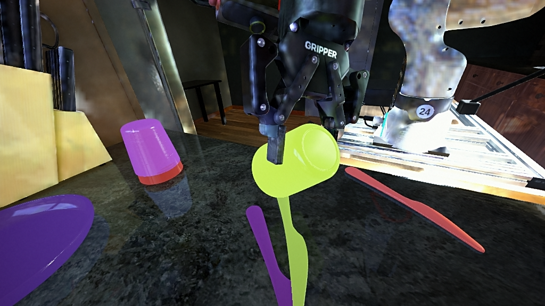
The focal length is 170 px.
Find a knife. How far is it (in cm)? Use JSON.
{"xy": [65, 52], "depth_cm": 30.7}
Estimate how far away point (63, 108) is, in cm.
31.8
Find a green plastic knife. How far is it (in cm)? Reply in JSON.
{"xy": [299, 282], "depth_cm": 16.0}
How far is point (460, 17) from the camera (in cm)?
34.4
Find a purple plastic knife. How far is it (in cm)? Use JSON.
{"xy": [279, 278], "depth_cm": 16.5}
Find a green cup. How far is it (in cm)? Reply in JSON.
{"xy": [302, 163], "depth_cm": 15.1}
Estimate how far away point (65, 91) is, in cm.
31.5
